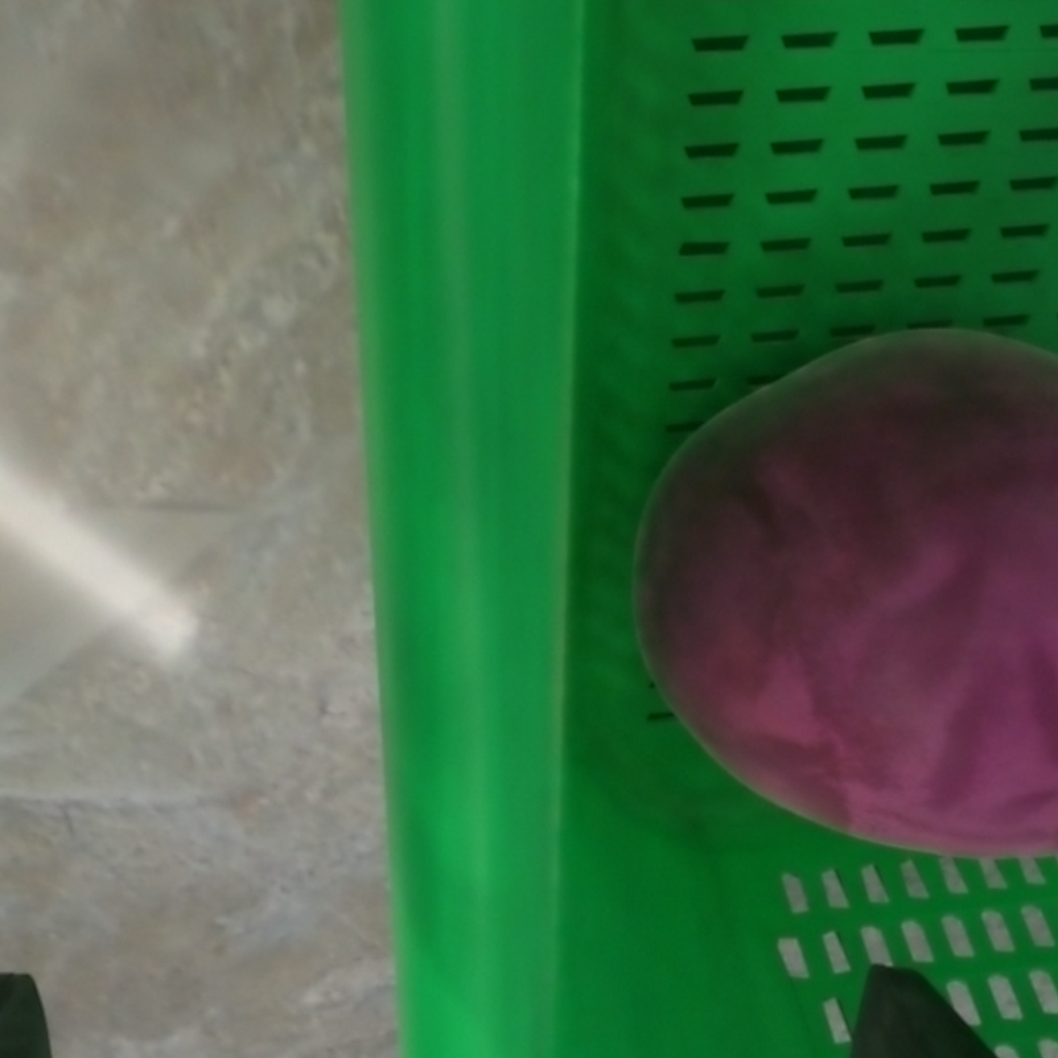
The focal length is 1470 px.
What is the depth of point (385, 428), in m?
0.105
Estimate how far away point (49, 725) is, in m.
0.235
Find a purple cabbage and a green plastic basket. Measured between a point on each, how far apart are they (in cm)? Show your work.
Purple cabbage: pixel (945, 679), depth: about 16.0 cm
Green plastic basket: pixel (596, 1024), depth: about 21.1 cm
Gap in the image plane: about 6.4 cm
Depth gap = 21.1 - 16.0 = 5.1 cm
Distance = sqrt(gap in the image plane^2 + depth gap^2) = sqrt(6.4^2 + 5.1^2) = 8.2 cm
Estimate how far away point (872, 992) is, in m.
0.099
